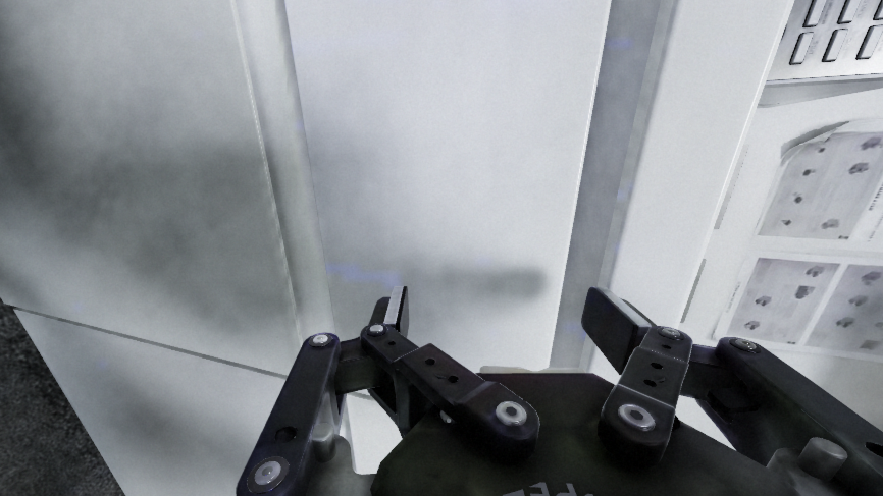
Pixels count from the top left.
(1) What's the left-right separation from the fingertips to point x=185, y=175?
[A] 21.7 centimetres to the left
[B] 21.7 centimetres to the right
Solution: [A]
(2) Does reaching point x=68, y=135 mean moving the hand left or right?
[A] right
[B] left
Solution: [B]
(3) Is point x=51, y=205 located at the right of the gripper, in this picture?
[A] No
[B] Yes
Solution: [A]
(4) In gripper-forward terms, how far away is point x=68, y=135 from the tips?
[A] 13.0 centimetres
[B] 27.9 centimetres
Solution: [A]
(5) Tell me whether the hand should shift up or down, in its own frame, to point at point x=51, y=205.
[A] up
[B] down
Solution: [A]
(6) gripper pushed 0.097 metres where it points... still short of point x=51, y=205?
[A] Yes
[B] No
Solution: [A]
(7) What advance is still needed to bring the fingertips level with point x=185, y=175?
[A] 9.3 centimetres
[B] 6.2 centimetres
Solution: [A]
